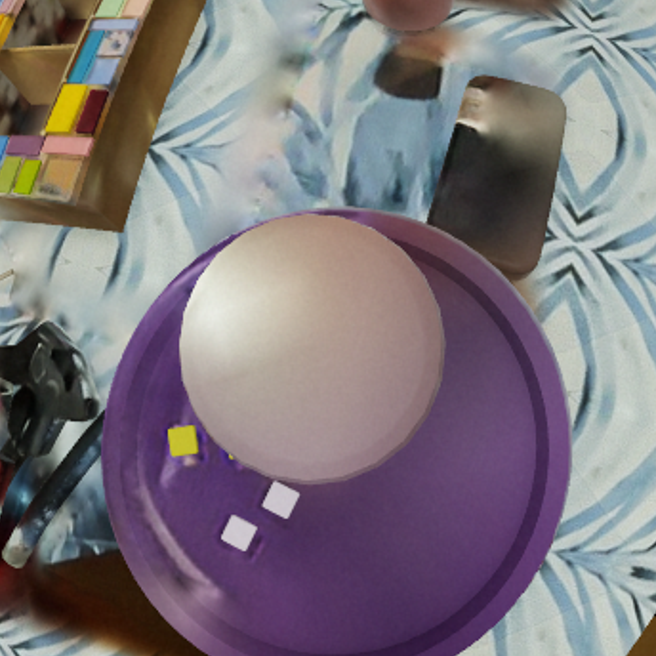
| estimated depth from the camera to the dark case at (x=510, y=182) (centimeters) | 28.2 |
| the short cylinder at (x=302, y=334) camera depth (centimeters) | 16.2 |
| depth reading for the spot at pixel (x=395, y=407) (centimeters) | 15.6 |
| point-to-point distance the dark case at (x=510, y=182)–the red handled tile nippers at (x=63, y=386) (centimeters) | 27.1 |
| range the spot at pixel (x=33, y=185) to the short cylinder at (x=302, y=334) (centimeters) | 16.7 |
